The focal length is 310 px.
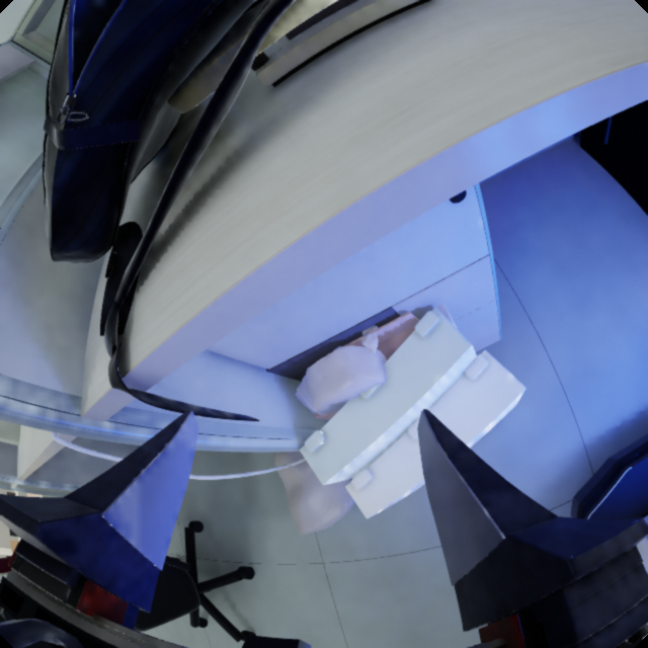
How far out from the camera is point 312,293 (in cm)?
35.0

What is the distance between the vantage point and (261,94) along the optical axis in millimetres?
208

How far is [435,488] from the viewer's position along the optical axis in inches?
3.31

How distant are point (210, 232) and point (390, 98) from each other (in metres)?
0.12

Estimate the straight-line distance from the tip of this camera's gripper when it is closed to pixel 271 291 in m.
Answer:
0.06

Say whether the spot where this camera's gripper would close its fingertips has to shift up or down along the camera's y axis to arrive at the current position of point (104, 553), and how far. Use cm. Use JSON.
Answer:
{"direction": "down", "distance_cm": 2.4}

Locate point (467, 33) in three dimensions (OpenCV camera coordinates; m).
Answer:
(0.080, -0.163, 0.105)

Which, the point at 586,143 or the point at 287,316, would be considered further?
the point at 586,143

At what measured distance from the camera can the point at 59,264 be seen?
253 millimetres

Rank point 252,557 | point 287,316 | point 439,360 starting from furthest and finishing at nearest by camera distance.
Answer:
1. point 252,557
2. point 439,360
3. point 287,316

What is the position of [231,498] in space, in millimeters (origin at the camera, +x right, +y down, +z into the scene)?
(-358, 675, 1027)

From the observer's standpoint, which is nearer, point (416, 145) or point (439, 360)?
point (416, 145)

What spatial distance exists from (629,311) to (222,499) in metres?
1.50

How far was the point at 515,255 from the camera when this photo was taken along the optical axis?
753 mm

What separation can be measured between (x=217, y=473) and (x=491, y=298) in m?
1.16

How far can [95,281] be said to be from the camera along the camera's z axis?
0.29 meters

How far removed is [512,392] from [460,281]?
0.609ft

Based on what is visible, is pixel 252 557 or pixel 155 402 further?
pixel 252 557

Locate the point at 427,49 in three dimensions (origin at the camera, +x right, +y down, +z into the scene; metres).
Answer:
(0.058, -0.153, 0.117)

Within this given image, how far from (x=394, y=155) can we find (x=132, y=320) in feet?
0.63

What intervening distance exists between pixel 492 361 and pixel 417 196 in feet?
1.33

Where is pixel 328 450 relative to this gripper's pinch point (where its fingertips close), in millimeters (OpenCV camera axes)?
(15, 158, 344)

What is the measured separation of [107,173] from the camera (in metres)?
0.14

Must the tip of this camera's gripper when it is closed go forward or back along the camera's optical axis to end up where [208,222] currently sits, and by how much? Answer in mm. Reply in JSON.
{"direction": "forward", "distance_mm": 57}

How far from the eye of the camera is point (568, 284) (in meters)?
0.65

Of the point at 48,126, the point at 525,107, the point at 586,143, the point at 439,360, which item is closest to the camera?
the point at 525,107

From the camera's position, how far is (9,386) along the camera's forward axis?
16.1cm
